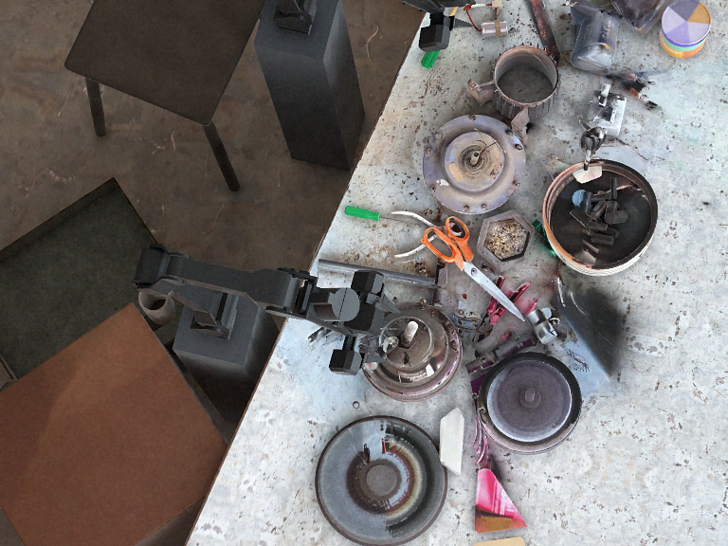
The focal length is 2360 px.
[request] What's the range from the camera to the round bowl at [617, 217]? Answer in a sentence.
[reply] In camera coordinates, the round bowl at [617, 217] has a depth of 4.40 metres.
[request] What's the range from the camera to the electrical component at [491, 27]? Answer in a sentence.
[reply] In camera coordinates, the electrical component at [491, 27] has a depth of 4.55 metres.
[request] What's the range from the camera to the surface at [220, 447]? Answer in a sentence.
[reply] In camera coordinates, the surface at [220, 447] has a depth of 4.47 metres.
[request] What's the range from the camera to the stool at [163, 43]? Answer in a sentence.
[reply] In camera coordinates, the stool at [163, 43] has a depth of 4.97 metres.
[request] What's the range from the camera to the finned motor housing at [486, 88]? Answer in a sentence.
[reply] In camera coordinates, the finned motor housing at [486, 88] has a depth of 4.47 metres.
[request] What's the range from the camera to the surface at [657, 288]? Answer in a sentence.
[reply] In camera coordinates, the surface at [657, 288] has a depth of 4.45 metres.
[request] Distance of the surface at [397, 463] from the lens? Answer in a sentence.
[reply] The surface at [397, 463] lies at roughly 4.38 metres from the camera.
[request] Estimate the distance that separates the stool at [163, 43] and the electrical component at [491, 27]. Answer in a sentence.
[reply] The electrical component at [491, 27] lies at a distance from the stool at [163, 43] of about 0.79 metres.
